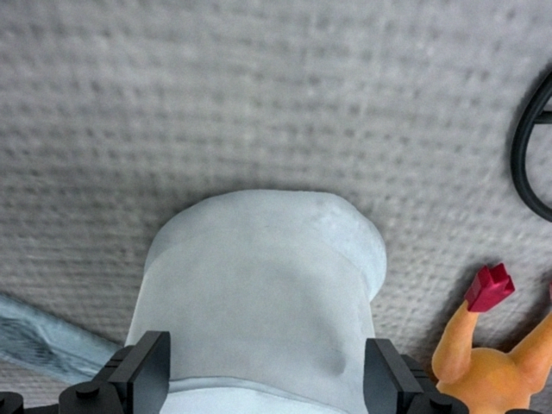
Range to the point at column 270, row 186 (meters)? 0.212
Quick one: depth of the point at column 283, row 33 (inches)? 6.3
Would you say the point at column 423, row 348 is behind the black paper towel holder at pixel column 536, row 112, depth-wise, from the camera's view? Yes.
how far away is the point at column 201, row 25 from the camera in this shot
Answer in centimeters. 15.8
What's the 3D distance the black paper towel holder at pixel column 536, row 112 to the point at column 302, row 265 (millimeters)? 108
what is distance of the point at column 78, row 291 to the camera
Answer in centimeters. 27.9
